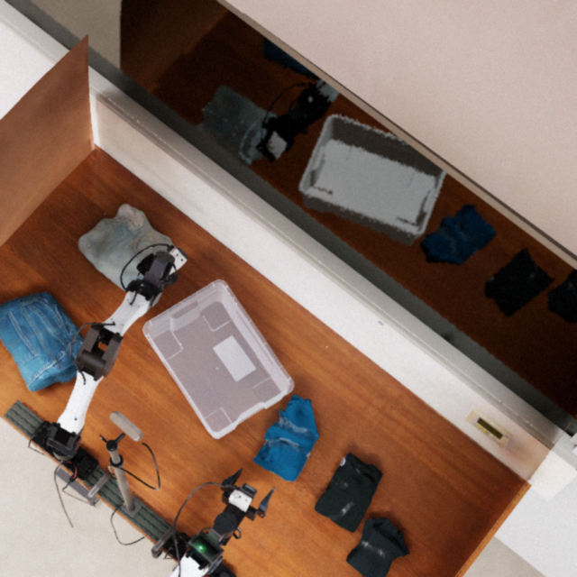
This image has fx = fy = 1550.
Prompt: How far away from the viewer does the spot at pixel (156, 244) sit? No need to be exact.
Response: 4.4 m

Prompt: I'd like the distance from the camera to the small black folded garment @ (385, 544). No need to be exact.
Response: 4.3 m

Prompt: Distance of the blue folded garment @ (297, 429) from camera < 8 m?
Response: yes

